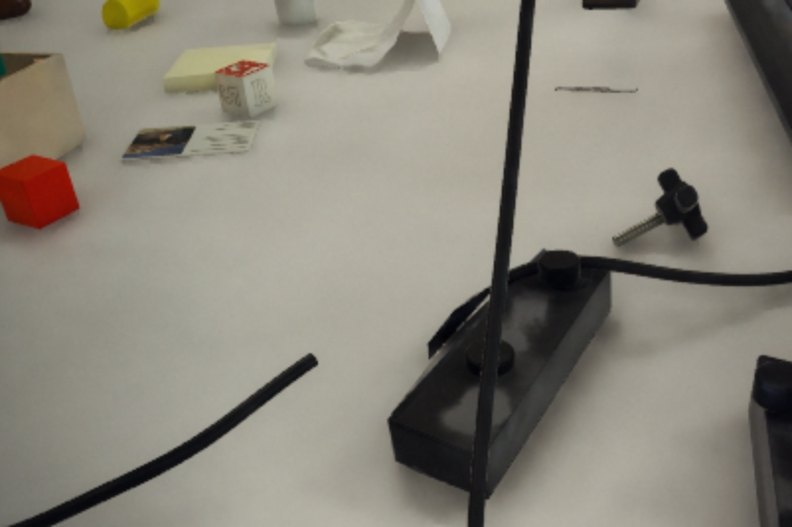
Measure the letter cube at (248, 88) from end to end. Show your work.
Real size ~ 4.0 cm
Edge pixels: (219, 94), (274, 83)
Apparent size = sqrt((274 - 219)**2 + (94 - 83)**2) = 56 px
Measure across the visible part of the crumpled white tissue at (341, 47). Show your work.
Real size ~ 8.5 cm
Edge pixels: (304, 59), (400, 29)
Apparent size = sqrt((400 - 304)**2 + (59 - 29)**2) = 101 px
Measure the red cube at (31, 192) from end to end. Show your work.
Real size ~ 4.0 cm
Edge pixels: (2, 204), (70, 178)
Apparent size = sqrt((70 - 2)**2 + (204 - 178)**2) = 73 px
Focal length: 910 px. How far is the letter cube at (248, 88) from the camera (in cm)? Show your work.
Depth = focal length * real size / apparent size = 910 * 4.0 / 56 = 65.0 cm
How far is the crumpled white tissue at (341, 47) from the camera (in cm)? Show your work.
Depth = focal length * real size / apparent size = 910 * 8.5 / 101 = 76.6 cm
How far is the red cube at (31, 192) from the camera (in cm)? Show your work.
Depth = focal length * real size / apparent size = 910 * 4.0 / 73 = 49.9 cm
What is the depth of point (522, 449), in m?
0.34
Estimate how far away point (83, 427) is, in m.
0.36
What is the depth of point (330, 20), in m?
0.86
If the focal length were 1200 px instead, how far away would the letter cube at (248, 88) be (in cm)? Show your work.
Depth = focal length * real size / apparent size = 1200 * 4.0 / 56 = 85.7 cm
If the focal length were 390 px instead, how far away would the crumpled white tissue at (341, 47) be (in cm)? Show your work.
Depth = focal length * real size / apparent size = 390 * 8.5 / 101 = 32.8 cm
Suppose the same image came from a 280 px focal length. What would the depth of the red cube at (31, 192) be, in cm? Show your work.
Depth = focal length * real size / apparent size = 280 * 4.0 / 73 = 15.3 cm
